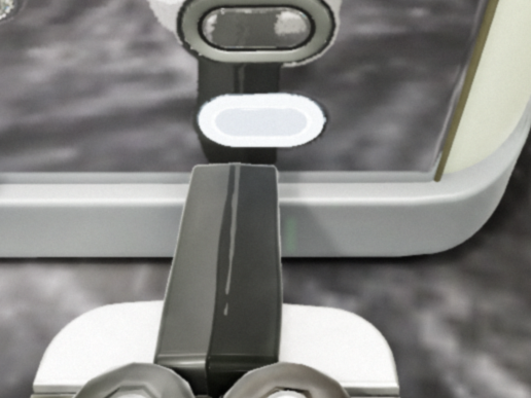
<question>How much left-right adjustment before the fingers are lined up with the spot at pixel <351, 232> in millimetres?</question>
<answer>right 18 millimeters</answer>
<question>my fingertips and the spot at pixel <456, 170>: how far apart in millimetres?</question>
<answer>~35 millimeters</answer>
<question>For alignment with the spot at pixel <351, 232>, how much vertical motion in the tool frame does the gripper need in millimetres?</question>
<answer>down 8 millimeters</answer>
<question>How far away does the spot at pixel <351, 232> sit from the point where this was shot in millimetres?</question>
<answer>~108 millimeters</answer>
